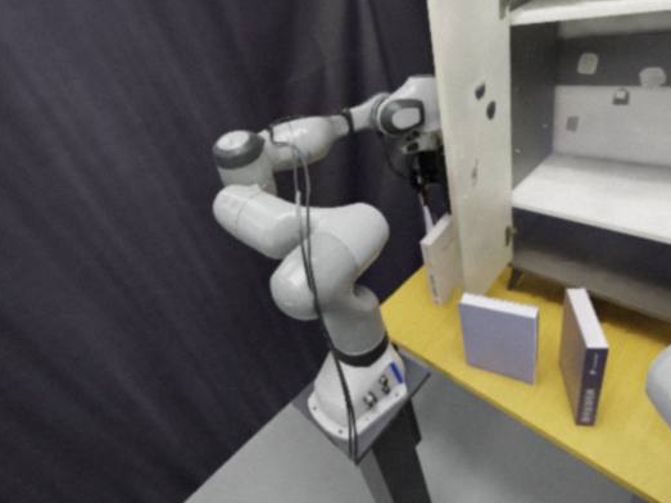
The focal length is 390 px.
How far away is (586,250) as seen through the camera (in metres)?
1.094

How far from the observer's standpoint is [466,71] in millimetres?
707

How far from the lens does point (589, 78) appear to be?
969 millimetres

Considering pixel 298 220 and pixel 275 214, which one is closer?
pixel 298 220

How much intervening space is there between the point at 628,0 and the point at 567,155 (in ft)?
1.765

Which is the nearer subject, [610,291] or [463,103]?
[463,103]

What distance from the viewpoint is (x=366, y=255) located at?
2.195 ft

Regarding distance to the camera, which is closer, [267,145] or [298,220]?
[298,220]

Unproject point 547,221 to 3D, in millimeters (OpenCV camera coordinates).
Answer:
(666, -109, 1230)

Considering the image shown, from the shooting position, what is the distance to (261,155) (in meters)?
0.826

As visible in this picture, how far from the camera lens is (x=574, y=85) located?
1003mm

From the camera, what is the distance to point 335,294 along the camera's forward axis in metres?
0.632

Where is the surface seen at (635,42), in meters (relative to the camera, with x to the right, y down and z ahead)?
(0.684, -0.485, 0.859)

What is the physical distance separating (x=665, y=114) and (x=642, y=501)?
0.831 meters

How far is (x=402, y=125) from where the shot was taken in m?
0.921

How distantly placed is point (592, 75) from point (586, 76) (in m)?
0.012

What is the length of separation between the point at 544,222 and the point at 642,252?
0.263 m
